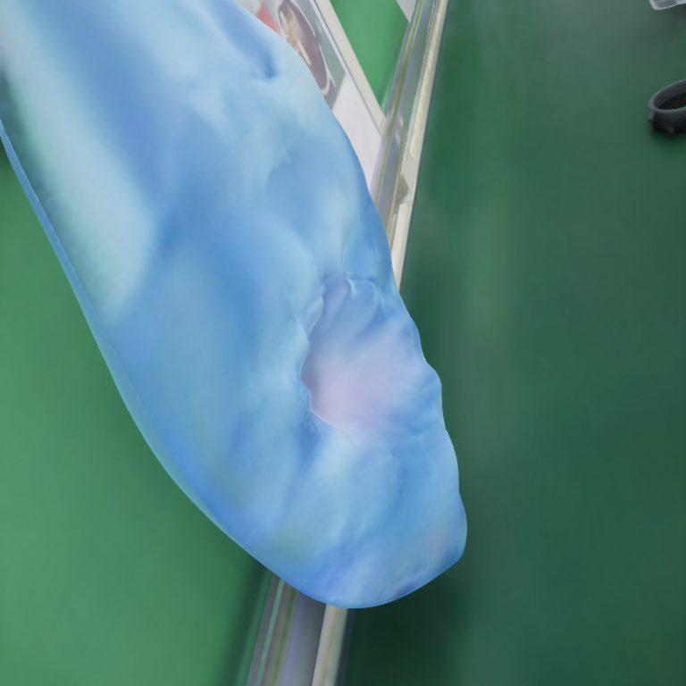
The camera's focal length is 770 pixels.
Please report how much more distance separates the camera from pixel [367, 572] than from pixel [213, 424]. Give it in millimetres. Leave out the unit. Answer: 45
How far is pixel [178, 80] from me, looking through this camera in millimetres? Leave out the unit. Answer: 218
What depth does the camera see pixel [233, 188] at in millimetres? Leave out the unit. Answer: 224
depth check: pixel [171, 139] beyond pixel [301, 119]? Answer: No.
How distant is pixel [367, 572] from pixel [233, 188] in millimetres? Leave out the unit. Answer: 131
